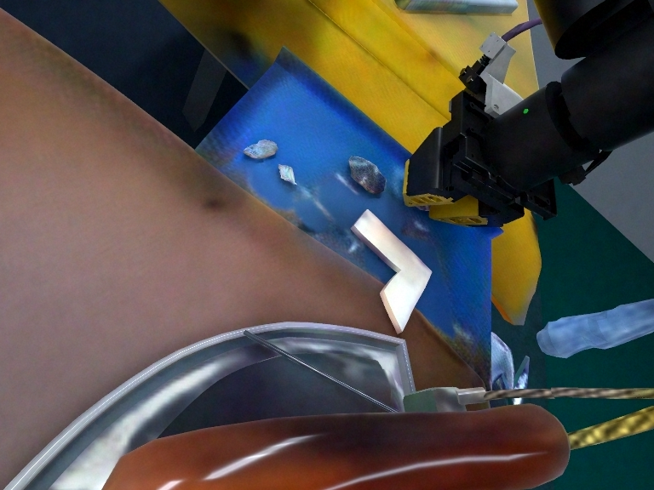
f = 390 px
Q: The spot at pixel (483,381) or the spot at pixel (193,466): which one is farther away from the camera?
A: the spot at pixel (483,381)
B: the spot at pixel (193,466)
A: A
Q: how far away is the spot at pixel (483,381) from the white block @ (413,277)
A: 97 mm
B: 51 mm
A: A
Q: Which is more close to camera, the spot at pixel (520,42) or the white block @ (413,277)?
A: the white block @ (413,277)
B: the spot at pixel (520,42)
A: A
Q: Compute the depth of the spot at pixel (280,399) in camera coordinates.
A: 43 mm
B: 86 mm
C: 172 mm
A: C
